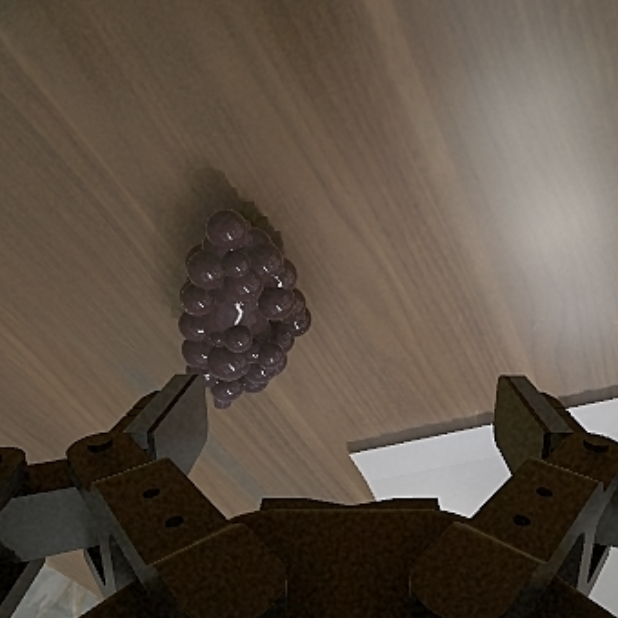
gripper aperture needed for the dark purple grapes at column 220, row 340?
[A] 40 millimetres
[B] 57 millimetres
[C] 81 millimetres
[C]
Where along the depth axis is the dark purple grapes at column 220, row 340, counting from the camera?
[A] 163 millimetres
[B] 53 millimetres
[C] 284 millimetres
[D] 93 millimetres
[C]
